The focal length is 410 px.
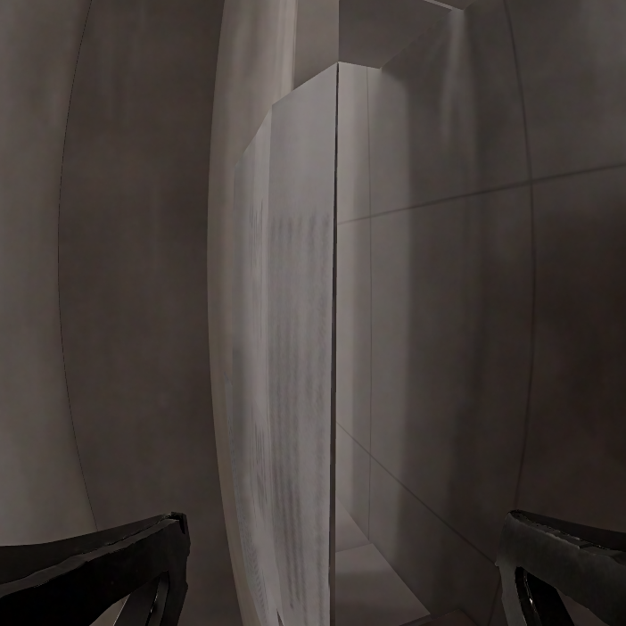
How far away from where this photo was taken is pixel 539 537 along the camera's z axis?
0.188 ft

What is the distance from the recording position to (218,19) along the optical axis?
498mm

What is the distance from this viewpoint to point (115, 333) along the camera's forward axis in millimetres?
528

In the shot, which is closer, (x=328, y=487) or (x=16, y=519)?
(x=328, y=487)

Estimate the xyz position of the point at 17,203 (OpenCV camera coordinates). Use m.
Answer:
(-0.305, -0.100, 0.338)

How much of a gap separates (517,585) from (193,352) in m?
0.542

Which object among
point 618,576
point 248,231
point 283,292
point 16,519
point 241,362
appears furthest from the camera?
point 16,519

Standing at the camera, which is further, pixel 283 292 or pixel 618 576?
pixel 283 292

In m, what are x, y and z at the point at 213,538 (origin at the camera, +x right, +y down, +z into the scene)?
(-0.167, 0.377, 0.610)

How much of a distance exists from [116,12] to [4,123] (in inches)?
12.58

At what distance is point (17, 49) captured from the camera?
262 millimetres

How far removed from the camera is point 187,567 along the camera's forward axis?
0.604m

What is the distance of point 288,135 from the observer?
107 millimetres

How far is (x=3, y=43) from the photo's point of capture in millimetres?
232

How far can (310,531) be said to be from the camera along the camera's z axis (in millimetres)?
114

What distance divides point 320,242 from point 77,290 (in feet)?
1.707

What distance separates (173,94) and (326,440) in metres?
0.559

